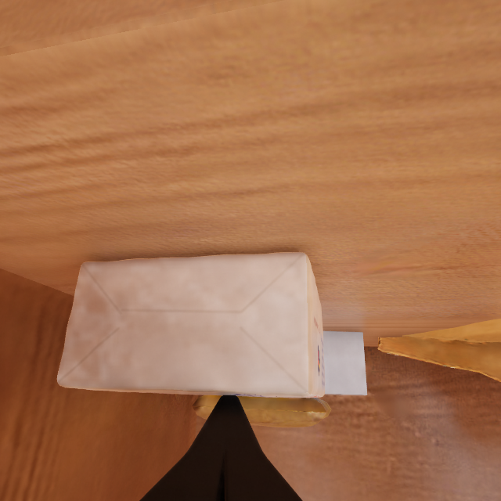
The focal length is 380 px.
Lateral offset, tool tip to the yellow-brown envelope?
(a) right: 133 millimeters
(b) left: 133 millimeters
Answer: (a)
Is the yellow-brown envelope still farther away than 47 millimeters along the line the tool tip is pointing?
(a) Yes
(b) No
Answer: (a)
